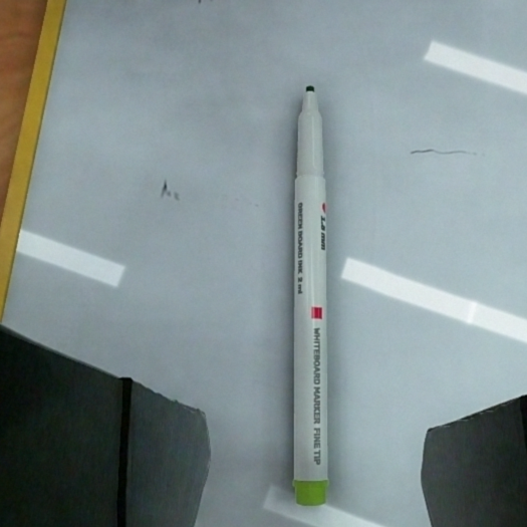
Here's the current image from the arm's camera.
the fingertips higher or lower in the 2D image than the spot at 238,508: Higher.
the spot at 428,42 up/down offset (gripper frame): 6.8 cm up.
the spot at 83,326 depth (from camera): 15.7 cm.
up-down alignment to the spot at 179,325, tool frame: 1.4 cm down.
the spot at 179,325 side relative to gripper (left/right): Left.
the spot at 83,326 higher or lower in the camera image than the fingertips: Higher.
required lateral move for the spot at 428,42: Right.
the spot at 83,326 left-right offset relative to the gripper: 7.4 cm to the left.
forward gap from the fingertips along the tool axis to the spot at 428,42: 12.5 cm.
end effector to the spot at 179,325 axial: 6.6 cm.
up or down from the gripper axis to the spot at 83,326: Down.
